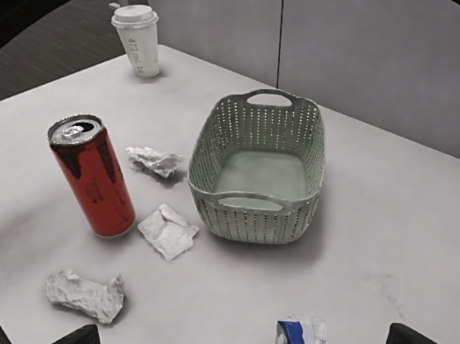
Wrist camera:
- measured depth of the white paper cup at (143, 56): 71.3 centimeters
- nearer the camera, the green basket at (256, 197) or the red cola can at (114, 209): the green basket
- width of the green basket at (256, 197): 16.1 centimeters
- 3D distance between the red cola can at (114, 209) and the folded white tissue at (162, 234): 6.4 centimeters
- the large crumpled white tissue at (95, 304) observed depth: 35.0 centimeters
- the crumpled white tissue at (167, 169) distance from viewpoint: 49.6 centimeters
